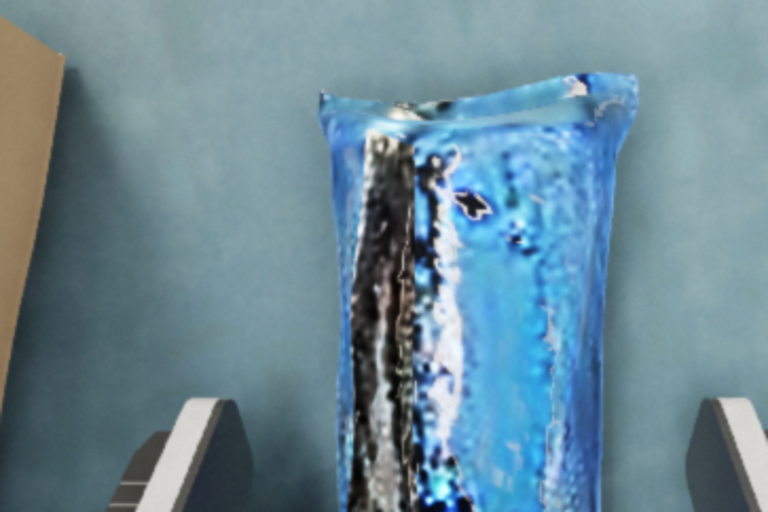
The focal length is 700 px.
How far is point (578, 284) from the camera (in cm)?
11.7
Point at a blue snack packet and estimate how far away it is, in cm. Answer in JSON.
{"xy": [428, 481], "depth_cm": 11.4}
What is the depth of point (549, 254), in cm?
11.4
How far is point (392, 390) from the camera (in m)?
0.11
